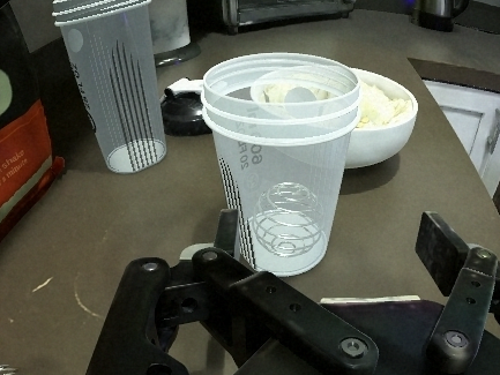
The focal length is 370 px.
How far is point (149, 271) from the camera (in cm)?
10.6
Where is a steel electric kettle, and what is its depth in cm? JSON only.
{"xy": [441, 22], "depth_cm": 87.1}
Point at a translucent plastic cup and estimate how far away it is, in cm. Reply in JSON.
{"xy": [289, 128], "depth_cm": 16.6}
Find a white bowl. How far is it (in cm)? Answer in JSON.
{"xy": [368, 145], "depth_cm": 28.1}
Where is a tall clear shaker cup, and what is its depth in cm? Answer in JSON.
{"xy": [105, 54], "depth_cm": 26.7}
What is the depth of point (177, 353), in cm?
21.5
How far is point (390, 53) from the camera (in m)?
0.660
